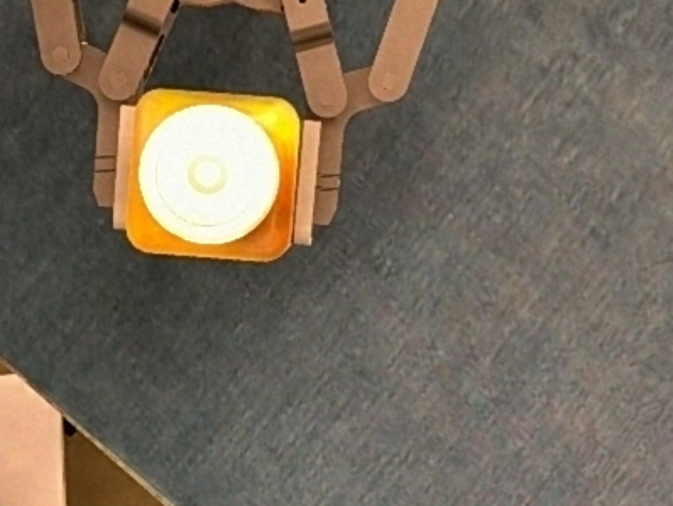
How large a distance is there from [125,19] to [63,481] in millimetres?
681

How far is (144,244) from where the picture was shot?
0.751m

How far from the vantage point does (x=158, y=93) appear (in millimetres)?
750

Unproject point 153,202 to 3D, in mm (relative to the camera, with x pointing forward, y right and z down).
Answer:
(727, -51, -14)

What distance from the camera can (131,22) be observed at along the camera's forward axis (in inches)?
30.70

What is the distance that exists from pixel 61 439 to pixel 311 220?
0.668 metres

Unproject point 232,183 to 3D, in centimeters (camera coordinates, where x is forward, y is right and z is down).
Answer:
(72.8, -2.9, -1.9)

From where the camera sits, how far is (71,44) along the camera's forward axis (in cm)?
78.2

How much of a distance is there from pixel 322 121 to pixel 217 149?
67 mm

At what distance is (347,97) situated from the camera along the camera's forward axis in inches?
30.97

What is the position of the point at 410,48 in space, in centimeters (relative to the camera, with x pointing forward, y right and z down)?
(78.1, 2.2, -6.1)

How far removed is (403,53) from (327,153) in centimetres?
3.8

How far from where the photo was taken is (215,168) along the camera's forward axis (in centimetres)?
72.8

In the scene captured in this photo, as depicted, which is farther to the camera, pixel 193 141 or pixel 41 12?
pixel 41 12

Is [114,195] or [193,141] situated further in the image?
[114,195]

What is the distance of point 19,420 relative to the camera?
4.681 feet

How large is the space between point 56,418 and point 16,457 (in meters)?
0.031

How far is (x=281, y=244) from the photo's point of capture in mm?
751

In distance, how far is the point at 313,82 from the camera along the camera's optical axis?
2.564 ft

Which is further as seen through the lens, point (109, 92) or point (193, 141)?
point (109, 92)
